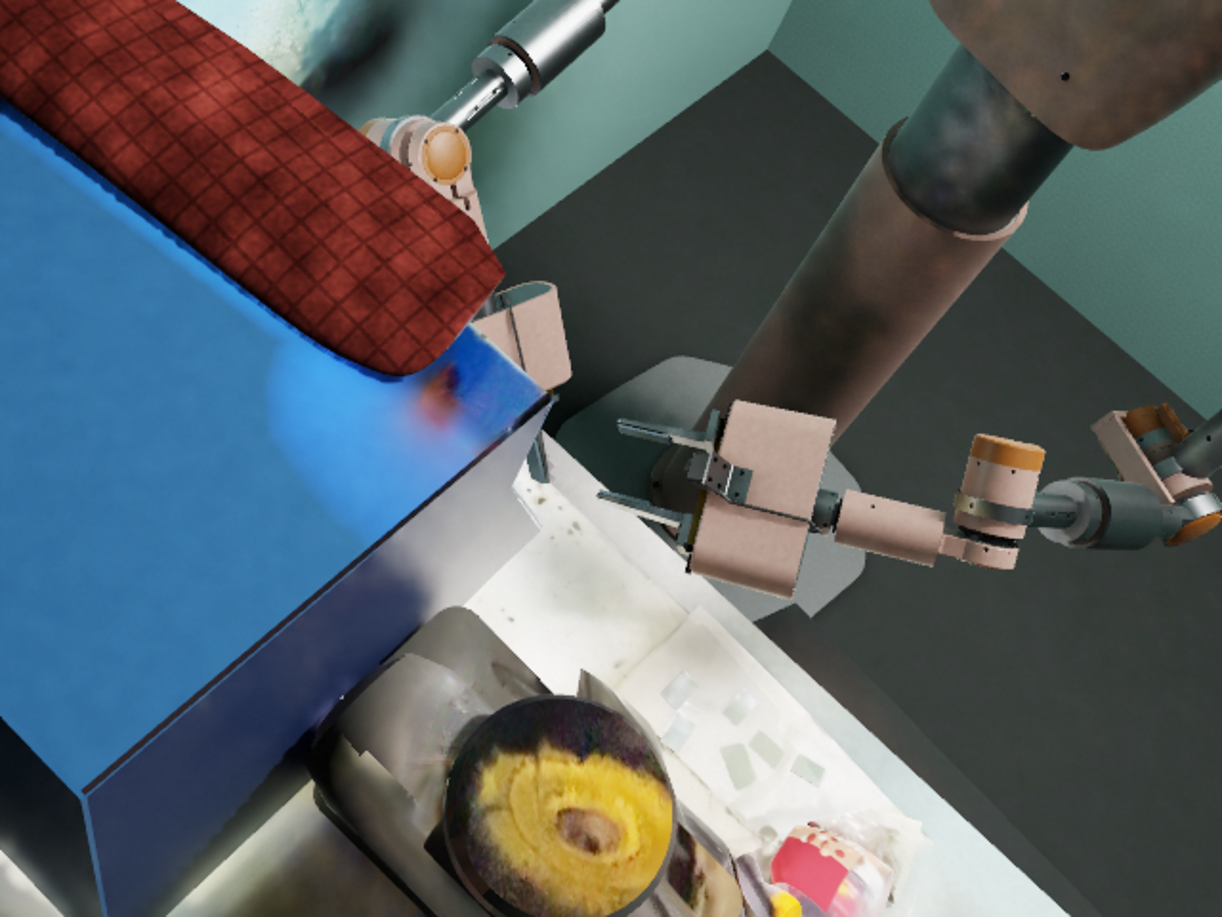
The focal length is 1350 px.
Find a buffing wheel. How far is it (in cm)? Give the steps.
Position in the image: (526, 788)
Edges: (442, 805), (675, 805)
Size in the image = 675 - 442 = 233 px
True size ~ 13.7 cm
Distance = focal length * true size / size in the image = 1350 * 13.7 / 233 = 79.4 cm
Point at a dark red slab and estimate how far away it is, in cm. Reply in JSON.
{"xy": [243, 169], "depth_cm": 72.0}
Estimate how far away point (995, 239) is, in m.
1.454
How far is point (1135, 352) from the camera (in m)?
2.585
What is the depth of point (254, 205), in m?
0.716
